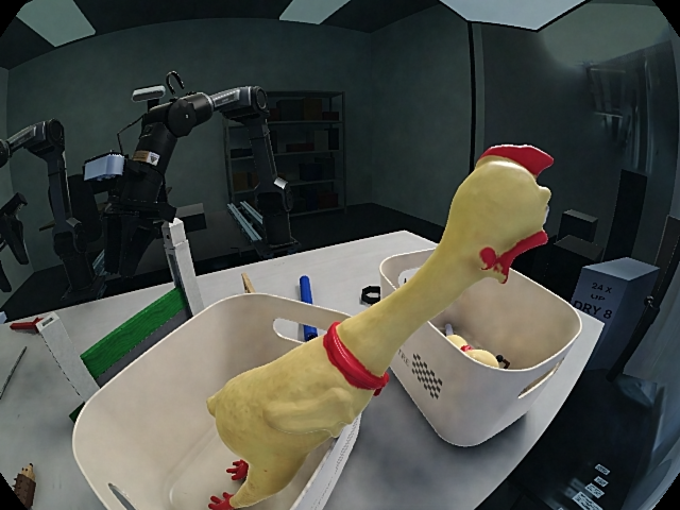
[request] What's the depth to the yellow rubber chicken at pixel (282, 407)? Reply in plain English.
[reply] Somewhere near 5.3 inches.
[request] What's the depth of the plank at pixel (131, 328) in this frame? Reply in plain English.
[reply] 11.6 inches or so.
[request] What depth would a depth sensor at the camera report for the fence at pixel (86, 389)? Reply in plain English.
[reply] About 8.2 inches from the camera.
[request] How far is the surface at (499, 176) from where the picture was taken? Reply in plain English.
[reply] Depth: 4.6 inches.
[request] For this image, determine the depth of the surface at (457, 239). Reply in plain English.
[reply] 5.2 inches or so.
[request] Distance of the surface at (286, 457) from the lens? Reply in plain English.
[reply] Around 5.3 inches.
